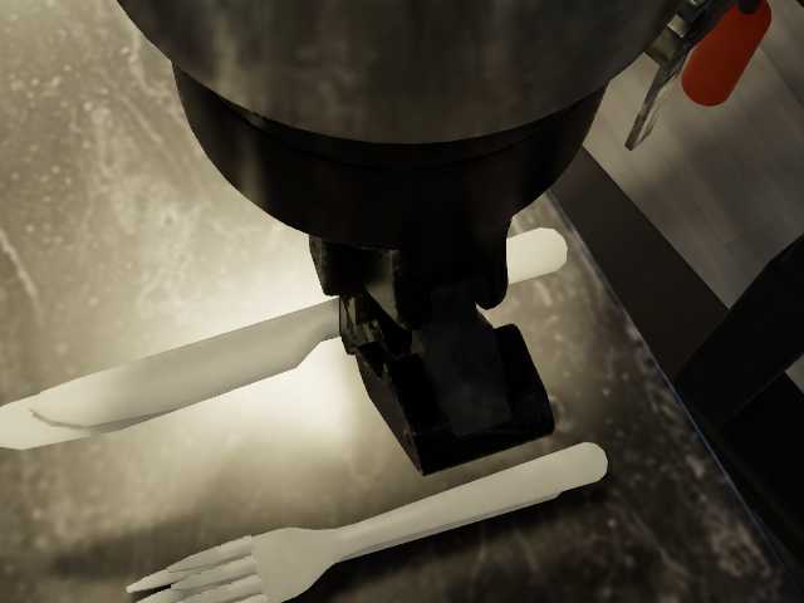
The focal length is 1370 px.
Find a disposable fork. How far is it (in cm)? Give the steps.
Position in the image: (299, 557)
Endpoints: (190, 589), (604, 475)
Size in pixels = √((604 − 190)² + (589 − 475)²) = 429 px
True size ≈ 13.1 cm
Distance = focal length × true size ÷ size in pixels = 1370 × 13.1 ÷ 429 = 41.8 cm
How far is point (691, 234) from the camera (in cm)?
134.5
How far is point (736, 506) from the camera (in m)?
0.431
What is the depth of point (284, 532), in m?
0.419
